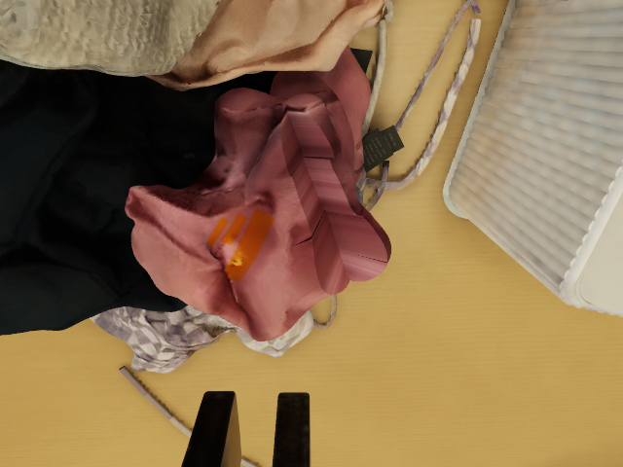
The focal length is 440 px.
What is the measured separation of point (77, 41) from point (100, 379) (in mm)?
341

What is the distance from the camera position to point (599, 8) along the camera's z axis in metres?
0.219

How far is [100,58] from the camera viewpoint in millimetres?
188

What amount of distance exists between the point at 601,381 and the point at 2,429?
1.990ft

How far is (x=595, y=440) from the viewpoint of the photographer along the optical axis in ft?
1.555

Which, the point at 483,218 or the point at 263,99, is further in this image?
the point at 483,218

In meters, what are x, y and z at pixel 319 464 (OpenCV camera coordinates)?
(0.009, 0.251, 0.475)

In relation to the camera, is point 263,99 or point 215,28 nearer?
point 215,28

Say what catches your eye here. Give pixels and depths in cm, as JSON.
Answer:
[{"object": "thin greyish cord", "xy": [126, 372], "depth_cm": 41.1}, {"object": "pink shirt", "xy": [231, 255], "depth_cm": 25.0}]

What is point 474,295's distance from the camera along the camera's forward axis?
0.396m

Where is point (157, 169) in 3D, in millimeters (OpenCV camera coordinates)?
(-95, -39, 269)

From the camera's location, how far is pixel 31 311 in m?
0.285

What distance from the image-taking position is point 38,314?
0.944 ft

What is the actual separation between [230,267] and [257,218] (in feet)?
0.123

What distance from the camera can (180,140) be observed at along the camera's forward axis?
0.936ft

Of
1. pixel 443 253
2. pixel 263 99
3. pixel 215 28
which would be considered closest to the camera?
pixel 215 28

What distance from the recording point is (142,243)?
25.1cm

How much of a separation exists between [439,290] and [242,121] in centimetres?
24.1
